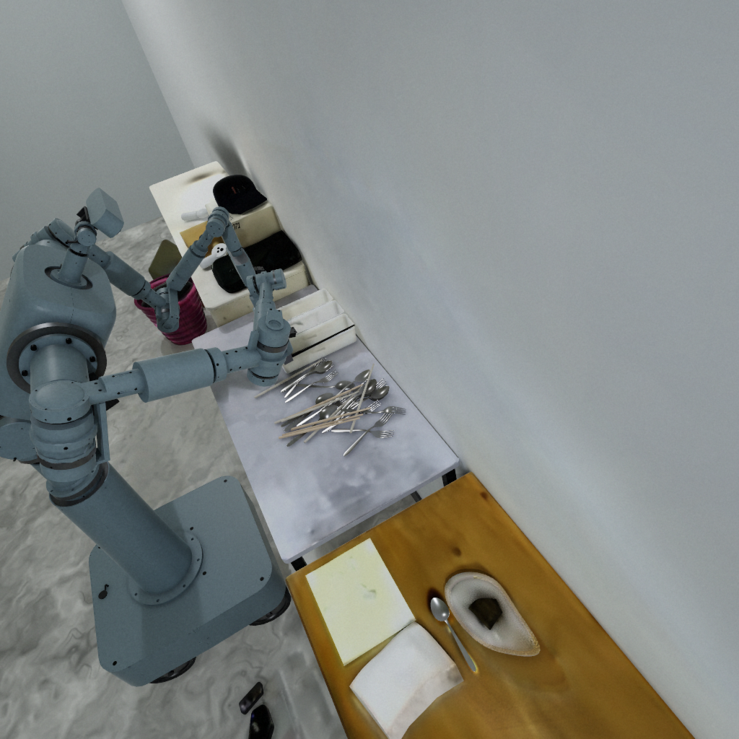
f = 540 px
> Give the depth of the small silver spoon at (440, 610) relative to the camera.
1094 millimetres.
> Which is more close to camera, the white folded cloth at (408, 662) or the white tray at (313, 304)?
The white folded cloth.
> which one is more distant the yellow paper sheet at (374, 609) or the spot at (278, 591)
The spot at (278, 591).
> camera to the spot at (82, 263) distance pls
1110 millimetres.
